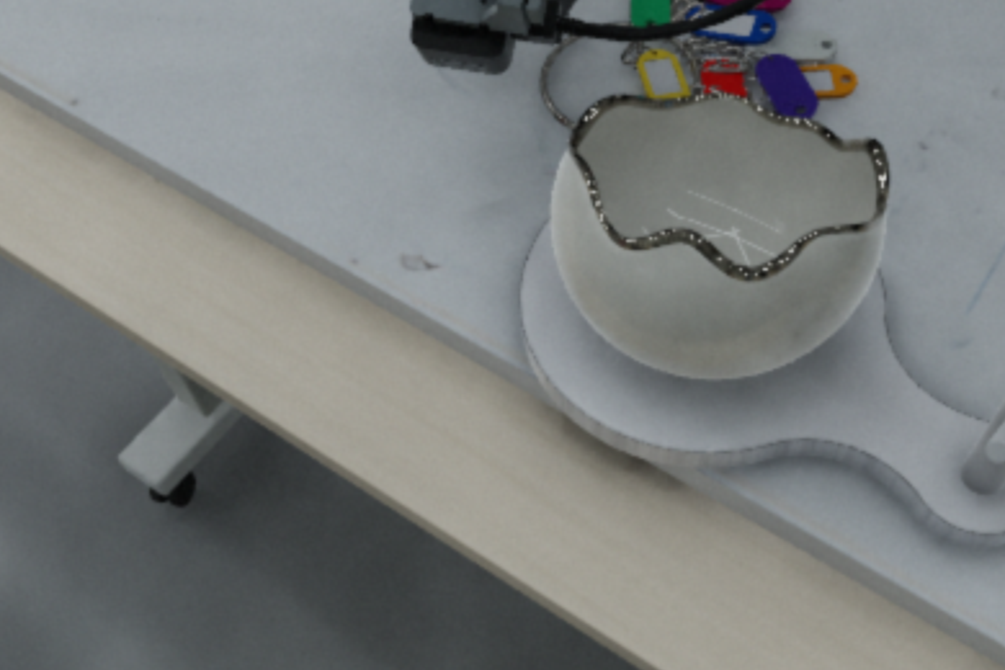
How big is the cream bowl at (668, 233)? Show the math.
True size ≈ 12.4 cm
Opposite edges: (552, 235), (883, 235)
Size in the image = 883 - 552 = 331 px
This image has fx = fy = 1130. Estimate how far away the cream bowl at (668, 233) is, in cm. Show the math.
Distance = focal length · true size / size in the image = 1130 · 12.4 / 331 = 42.3 cm
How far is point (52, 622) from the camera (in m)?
1.16
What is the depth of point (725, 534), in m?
0.50
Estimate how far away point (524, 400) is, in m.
0.54
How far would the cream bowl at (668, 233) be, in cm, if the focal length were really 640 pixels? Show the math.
Distance = focal length · true size / size in the image = 640 · 12.4 / 331 = 24.0 cm
